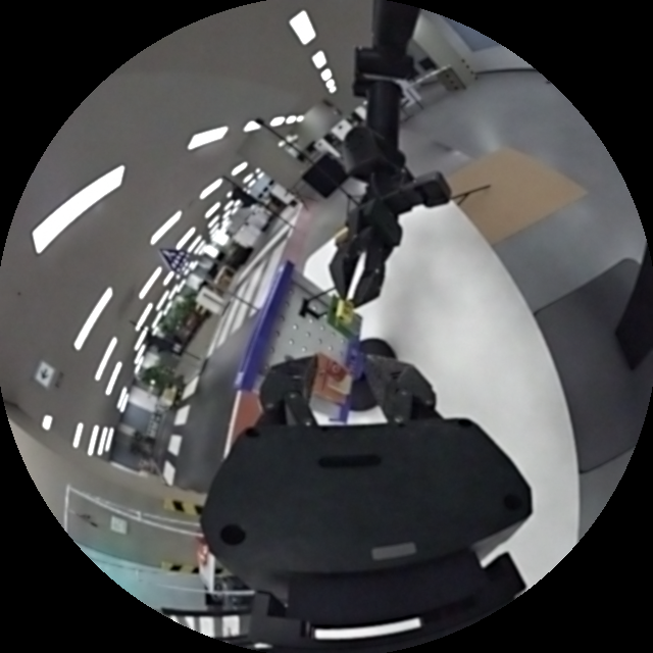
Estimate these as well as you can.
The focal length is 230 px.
Assess if the spot at pixel x=536, y=470 is at a larger distance from the camera than the spot at pixel x=486, y=381.

No

How far away does the rail at x=272, y=298 sit from the point where this was shot (cm)? Number only.

30.7

Which object, the spot at pixel x=348, y=267 or the spot at pixel x=377, y=169, has more distance to the camera?

spot at pixel x=377, y=169

Say how far the spot at pixel x=486, y=381 is from the rail at x=272, y=298. Give it in cm. Number only.

31.8

How far is the spot at pixel x=250, y=377 from where the picture was taken (cm)? Number only.

25.6

Along the optical axis, what's the offset from the spot at pixel x=526, y=441 to the spot at pixel x=387, y=189 (cm)? Number only.

17.8

Find the distance between the spot at pixel x=377, y=169 and the spot at pixel x=526, y=441. Give it in cm. Number only.

47.3

